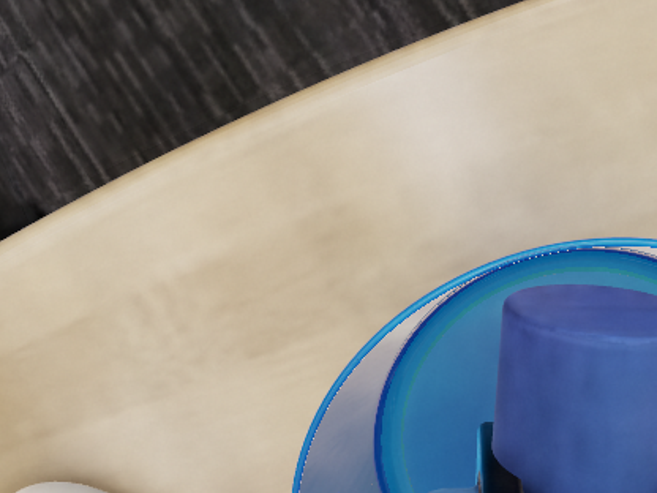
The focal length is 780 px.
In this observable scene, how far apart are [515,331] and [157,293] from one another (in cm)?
9.4

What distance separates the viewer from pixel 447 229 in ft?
0.561

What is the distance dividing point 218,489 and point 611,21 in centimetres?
15.0

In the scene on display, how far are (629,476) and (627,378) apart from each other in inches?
0.73

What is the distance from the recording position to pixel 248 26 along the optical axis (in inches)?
44.39

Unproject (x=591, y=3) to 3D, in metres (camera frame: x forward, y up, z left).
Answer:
(0.154, 0.053, -0.054)

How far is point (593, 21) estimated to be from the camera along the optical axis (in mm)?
155

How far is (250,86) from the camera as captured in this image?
1147 millimetres

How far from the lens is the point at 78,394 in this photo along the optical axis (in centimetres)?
20.0

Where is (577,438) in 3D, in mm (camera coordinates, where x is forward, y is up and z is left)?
(123, -32, -42)

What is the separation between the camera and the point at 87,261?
0.190 meters

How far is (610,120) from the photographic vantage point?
159mm

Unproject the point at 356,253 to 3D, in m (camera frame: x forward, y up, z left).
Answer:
(0.176, -0.002, -0.006)

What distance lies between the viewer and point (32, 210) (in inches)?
50.07

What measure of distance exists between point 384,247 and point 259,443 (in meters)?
0.060

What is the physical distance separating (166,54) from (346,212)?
41.68 inches

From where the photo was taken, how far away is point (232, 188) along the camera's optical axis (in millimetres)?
179
